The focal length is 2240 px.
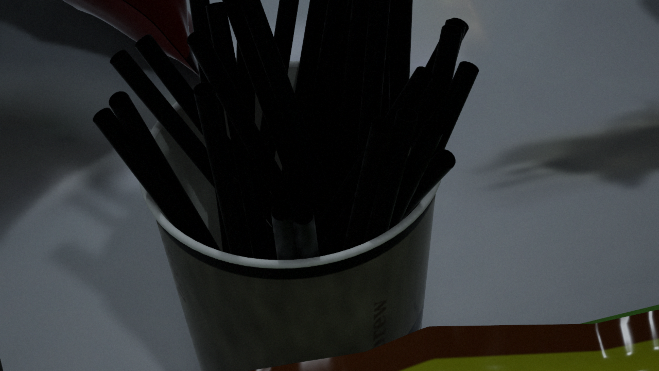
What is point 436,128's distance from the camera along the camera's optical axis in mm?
493

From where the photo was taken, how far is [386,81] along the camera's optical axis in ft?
1.753

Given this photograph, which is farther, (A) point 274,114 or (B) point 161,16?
(B) point 161,16

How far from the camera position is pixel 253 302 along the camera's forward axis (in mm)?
517

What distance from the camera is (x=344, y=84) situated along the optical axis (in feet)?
1.776

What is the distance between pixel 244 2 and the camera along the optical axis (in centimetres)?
53.4

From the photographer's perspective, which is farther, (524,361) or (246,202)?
(246,202)

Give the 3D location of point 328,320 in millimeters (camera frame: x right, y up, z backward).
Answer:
(0, -32, -522)

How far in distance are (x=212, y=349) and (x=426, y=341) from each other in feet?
0.304

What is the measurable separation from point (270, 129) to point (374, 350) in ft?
0.329

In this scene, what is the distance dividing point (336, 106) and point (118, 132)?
65 millimetres

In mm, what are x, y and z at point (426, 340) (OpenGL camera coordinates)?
(20, -32, -464)

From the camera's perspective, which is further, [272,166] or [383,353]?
[272,166]

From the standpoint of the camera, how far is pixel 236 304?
521 mm

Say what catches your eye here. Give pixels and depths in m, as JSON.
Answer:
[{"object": "black straw", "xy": [146, 46], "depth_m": 0.532}]

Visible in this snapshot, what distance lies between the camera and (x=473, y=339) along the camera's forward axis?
0.466 metres

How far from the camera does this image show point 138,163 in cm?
51.3

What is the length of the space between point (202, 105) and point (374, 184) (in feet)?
0.140
